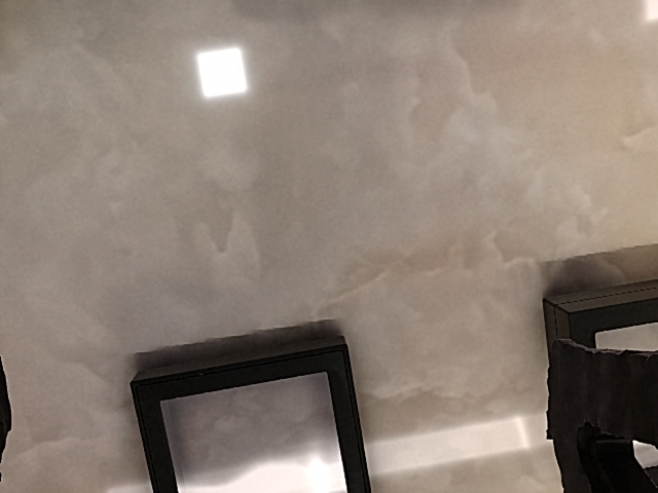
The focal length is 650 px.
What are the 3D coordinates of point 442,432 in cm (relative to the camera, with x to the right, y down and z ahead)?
(3.9, 6.5, 22.7)

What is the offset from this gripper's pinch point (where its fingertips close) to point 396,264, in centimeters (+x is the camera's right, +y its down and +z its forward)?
(3.0, -1.6, 11.8)

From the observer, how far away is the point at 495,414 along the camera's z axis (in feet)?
0.74

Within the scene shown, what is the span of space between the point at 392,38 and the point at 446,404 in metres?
0.12

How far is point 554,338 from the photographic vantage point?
21.5 centimetres

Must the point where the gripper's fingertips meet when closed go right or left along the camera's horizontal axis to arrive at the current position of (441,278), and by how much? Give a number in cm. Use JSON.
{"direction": "right", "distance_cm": 4.5}

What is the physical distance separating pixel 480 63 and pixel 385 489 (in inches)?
5.83

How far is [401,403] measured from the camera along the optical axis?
22.4cm

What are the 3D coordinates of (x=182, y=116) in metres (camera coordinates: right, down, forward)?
(-0.046, -0.041, 0.206)

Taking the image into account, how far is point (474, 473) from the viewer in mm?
230

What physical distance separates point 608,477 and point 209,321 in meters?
0.15

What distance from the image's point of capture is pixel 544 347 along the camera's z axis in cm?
22.5

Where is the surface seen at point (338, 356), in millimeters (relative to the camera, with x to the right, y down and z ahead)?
(3, 35, 209)

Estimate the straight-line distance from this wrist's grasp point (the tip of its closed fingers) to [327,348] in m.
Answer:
0.11

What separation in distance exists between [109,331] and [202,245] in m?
0.04

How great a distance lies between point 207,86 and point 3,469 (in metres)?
0.14

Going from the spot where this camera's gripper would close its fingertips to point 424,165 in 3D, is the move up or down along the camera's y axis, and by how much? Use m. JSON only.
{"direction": "up", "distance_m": 0.049}

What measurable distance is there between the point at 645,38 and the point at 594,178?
0.05m

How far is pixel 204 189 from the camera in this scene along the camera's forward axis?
210 millimetres

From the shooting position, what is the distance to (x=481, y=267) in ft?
0.72

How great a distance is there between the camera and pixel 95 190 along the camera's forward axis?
0.680 feet

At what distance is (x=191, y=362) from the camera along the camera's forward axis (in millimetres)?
216
